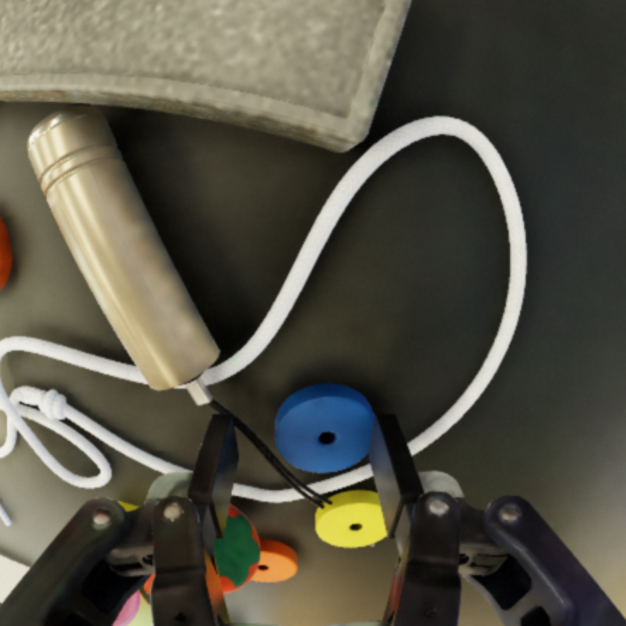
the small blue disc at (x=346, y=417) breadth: 3.3 centimetres.
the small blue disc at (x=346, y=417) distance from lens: 11.7 centimetres.
